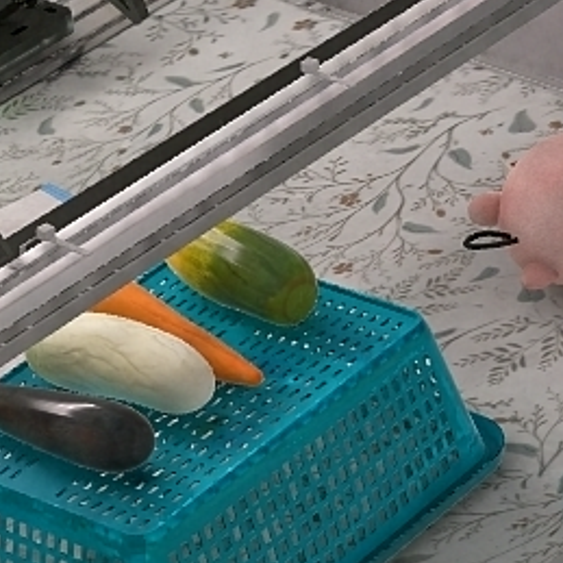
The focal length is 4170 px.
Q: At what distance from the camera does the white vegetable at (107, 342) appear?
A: About 8.2 ft
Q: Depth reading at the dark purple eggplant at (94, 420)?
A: About 8.0 ft
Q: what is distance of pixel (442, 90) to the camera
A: About 9.9 ft
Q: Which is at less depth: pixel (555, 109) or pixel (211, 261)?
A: Pixel (211, 261)
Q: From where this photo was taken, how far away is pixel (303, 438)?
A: About 8.1 ft
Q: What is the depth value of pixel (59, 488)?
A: About 8.0 ft
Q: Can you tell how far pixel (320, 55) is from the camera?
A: About 7.7 ft
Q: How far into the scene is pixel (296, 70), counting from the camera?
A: About 7.6 ft
